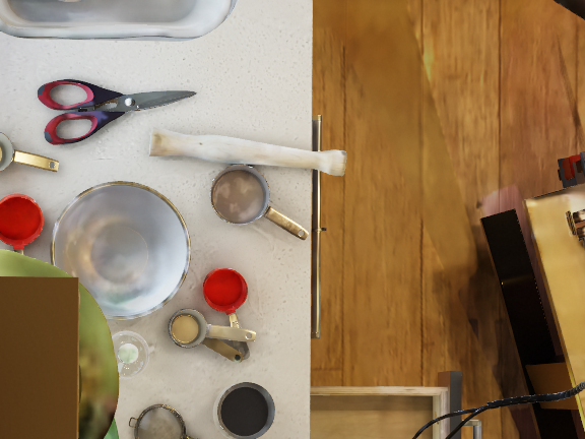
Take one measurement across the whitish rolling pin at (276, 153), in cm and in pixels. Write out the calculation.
True size ≈ 28.2 cm
Edges: (150, 141), (346, 161)
Size in the image = √((346 − 150)² + (161 − 141)²) = 197 px
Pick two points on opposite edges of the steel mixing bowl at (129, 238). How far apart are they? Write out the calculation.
True size ≈ 19.6 cm
Edges: (75, 197), (173, 295)
Size in the image = √((173 − 75)² + (295 − 197)²) = 139 px
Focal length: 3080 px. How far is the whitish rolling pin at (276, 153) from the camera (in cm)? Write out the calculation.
Depth = focal length × true size / size in the image = 3080 × 28.2 / 197 = 440.9 cm
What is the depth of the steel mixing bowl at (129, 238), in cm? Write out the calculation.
Depth = focal length × true size / size in the image = 3080 × 19.6 / 139 = 434.3 cm
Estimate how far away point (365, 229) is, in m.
5.374
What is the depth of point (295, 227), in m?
4.402
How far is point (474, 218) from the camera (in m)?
5.394
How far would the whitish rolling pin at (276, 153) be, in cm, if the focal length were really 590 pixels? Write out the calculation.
Depth = focal length × true size / size in the image = 590 × 28.2 / 197 = 84.5 cm
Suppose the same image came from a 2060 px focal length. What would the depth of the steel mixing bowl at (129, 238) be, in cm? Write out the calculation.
Depth = focal length × true size / size in the image = 2060 × 19.6 / 139 = 290.5 cm
